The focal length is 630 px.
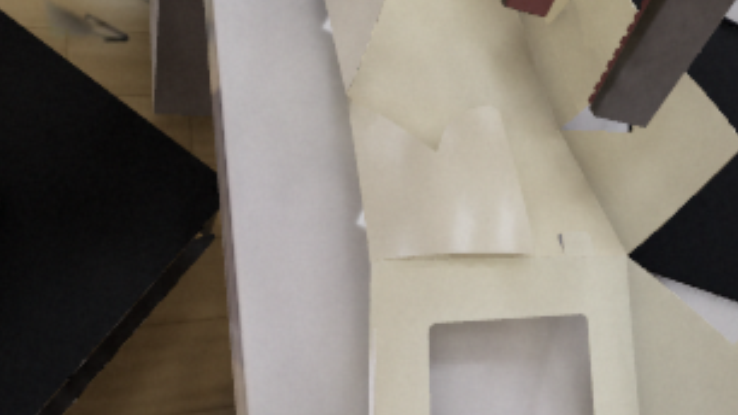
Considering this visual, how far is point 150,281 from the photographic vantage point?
0.781 metres

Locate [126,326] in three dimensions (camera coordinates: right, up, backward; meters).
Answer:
(-0.343, -0.167, -0.913)

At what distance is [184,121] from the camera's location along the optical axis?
1225 mm

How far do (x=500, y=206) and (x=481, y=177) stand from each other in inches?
0.59

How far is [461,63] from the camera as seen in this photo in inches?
13.28

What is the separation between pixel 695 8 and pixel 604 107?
0.037 metres

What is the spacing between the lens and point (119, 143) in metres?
0.829

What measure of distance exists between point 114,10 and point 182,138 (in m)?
0.314

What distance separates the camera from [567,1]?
13.27 inches

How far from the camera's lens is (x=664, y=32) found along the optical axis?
177 millimetres

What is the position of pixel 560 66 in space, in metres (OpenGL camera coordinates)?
(0.106, 0.078, -0.344)

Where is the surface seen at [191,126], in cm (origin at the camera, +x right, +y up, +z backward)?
(-34.4, 16.0, -122.6)

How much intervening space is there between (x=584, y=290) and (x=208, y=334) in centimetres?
91.3

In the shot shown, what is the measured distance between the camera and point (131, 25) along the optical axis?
1263 mm

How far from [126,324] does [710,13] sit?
2.914 ft

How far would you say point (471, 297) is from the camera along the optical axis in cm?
26.5

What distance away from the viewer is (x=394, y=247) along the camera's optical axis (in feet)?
0.831
